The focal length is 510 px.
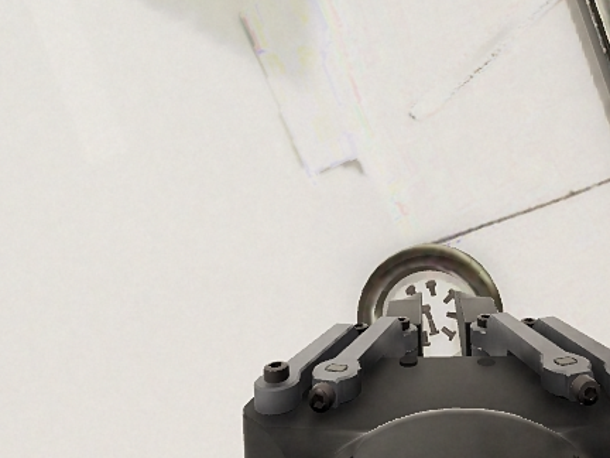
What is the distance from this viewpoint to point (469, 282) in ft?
0.789

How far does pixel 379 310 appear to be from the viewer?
25.6cm

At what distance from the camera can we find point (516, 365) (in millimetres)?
126

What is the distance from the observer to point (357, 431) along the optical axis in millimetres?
107

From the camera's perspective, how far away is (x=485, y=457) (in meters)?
0.073

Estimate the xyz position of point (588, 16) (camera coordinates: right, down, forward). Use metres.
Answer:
(0.132, -0.099, 0.206)

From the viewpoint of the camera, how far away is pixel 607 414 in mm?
100

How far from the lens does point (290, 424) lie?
113 millimetres

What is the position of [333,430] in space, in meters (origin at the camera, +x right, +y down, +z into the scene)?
(0.008, 0.039, 0.109)

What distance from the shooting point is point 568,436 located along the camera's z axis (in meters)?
0.094

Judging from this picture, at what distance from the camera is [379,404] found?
116 mm
